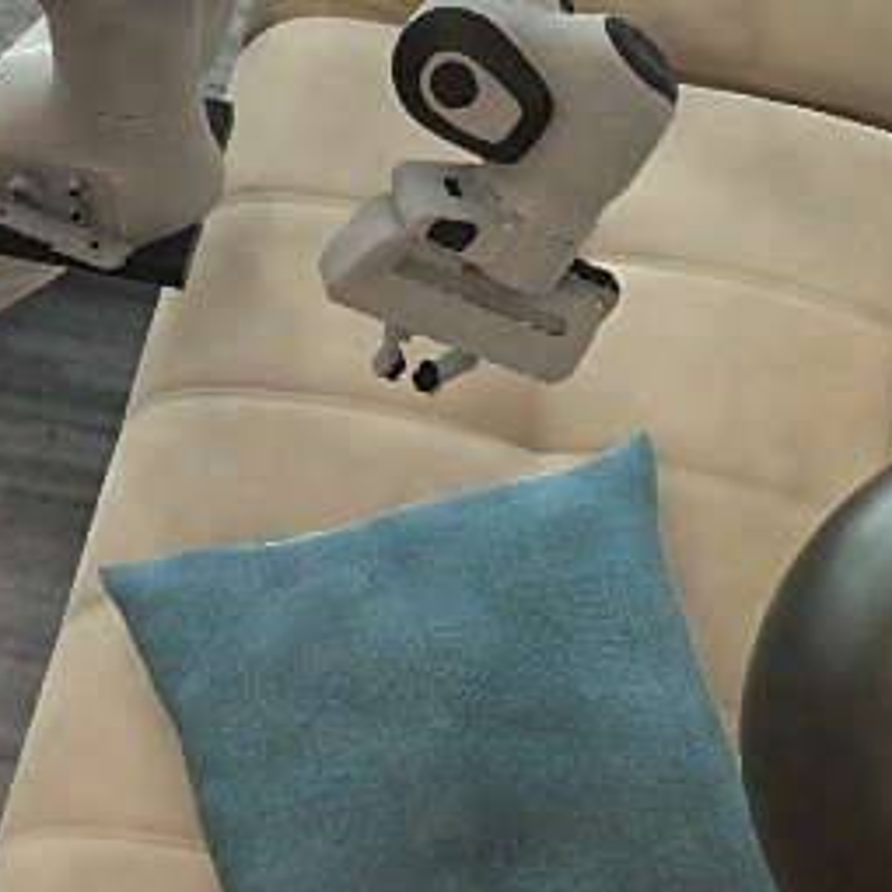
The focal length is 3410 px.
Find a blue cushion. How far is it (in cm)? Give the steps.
Location: (452, 659)
Endpoints: (196, 817), (705, 675)
Span in the image = √((705 - 196)² + (817 - 675)²) = 528 px
True span ≈ 37.7 cm
Depth = focal length · true span / span in the image = 3410 · 37.7 / 528 = 243.5 cm
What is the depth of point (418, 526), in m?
2.484
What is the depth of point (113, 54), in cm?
249.2
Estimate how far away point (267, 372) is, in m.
2.676
